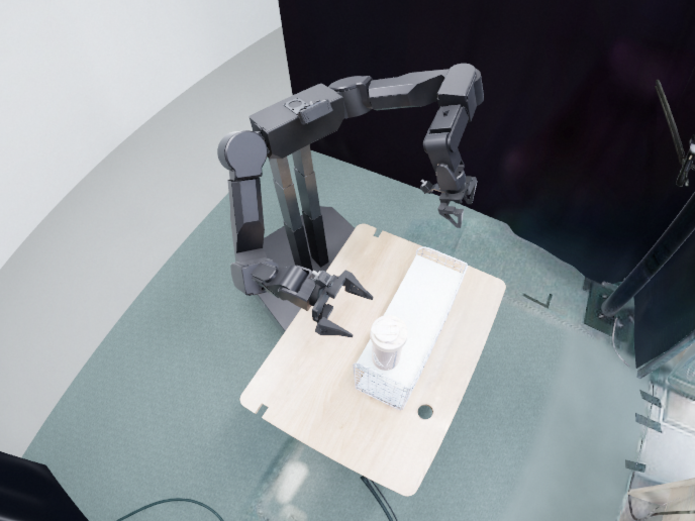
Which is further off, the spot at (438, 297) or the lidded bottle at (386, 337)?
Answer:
The spot at (438, 297).
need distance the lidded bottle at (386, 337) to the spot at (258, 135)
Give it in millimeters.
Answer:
623 mm.
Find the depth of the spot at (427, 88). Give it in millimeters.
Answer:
1048 mm.
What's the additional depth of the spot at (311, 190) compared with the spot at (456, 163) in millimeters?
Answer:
531 mm.
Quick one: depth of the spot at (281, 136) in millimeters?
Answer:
1029 mm.
